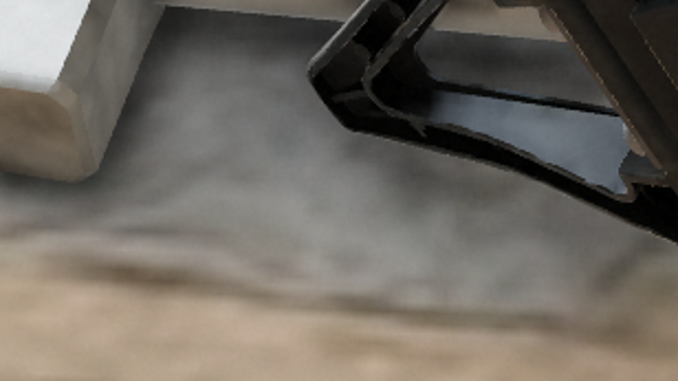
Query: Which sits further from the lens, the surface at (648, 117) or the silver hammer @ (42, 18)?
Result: the silver hammer @ (42, 18)
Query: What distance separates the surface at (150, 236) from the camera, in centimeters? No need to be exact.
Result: 25cm
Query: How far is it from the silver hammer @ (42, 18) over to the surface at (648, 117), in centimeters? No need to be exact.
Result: 10cm
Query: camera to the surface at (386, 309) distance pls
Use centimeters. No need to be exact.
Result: 24cm
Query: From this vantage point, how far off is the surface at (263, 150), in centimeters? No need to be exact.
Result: 27cm
